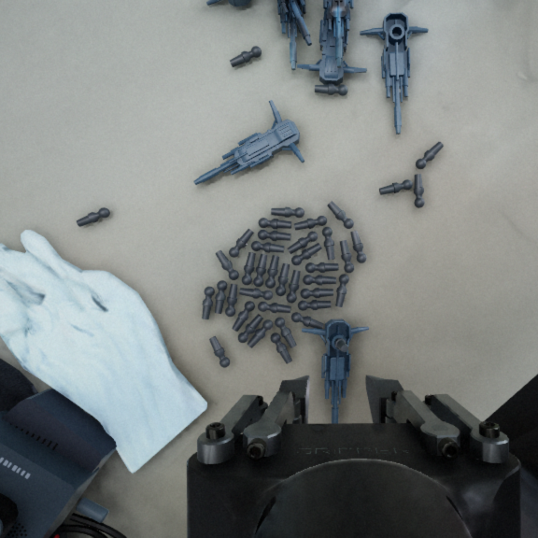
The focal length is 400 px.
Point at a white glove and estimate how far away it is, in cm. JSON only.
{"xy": [39, 309], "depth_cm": 27.1}
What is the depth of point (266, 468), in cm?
10.6
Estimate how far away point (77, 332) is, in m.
0.270
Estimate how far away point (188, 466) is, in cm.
10.8
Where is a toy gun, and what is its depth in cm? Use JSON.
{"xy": [336, 8], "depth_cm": 25.5}
